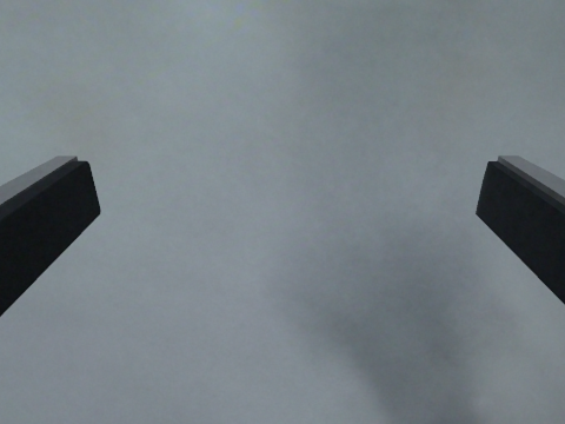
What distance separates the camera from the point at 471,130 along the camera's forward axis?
23.6 cm

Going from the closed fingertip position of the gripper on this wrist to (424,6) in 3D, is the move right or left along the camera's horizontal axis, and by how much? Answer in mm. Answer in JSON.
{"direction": "right", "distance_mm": 76}

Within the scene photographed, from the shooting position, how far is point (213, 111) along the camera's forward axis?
9.17 inches

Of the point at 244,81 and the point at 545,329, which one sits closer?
the point at 244,81

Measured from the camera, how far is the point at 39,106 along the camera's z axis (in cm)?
23.3

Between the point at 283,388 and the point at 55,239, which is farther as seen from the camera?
the point at 283,388

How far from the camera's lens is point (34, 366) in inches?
13.07

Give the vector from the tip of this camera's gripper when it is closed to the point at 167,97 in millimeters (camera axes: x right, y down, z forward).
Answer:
(-70, -63, 148)

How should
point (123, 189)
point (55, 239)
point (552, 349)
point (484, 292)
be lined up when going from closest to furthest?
point (55, 239) → point (123, 189) → point (484, 292) → point (552, 349)

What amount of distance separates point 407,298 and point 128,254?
0.213 m

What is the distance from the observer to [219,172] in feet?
0.822

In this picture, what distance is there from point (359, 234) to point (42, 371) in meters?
0.297

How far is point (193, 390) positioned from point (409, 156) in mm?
272

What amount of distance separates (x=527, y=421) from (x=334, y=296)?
24.1 cm

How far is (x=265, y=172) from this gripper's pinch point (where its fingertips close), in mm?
170

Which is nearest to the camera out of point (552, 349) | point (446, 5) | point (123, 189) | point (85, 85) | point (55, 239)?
point (55, 239)

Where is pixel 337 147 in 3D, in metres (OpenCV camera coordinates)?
(0.035, -0.041, 0.242)

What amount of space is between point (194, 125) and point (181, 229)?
7.5cm

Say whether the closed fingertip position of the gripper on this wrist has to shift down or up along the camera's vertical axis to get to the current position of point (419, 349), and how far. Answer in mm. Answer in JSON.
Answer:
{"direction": "down", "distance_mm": 120}

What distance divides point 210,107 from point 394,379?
275 millimetres

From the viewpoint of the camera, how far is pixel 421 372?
1.086 feet

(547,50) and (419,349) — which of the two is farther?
(419,349)

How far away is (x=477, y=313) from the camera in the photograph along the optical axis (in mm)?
301

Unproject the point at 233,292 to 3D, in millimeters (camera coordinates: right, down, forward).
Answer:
(-37, 62, 294)

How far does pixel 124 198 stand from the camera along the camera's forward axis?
26.0 centimetres

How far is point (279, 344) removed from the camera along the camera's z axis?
318 millimetres

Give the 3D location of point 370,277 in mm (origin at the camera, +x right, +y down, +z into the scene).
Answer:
(66, 49, 287)
